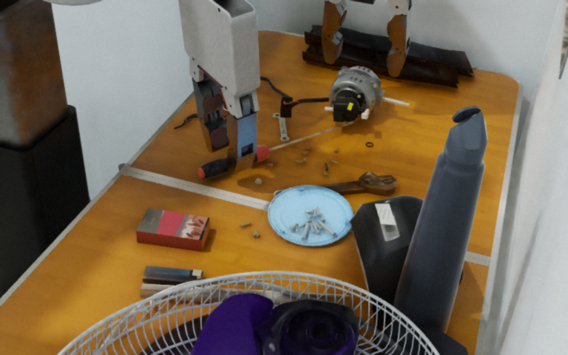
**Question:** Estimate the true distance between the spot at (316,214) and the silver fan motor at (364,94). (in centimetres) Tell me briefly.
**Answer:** My estimate is 29.1 centimeters.

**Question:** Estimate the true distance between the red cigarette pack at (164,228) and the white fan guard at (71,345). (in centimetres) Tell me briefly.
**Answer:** My estimate is 29.1 centimeters.

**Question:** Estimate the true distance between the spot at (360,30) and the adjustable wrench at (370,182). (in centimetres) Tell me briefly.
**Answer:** My estimate is 54.5 centimeters.

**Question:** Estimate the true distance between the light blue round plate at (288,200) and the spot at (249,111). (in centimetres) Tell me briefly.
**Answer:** My estimate is 15.5 centimeters.

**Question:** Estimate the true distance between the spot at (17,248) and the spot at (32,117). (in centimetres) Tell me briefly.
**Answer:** My estimate is 24.9 centimeters.

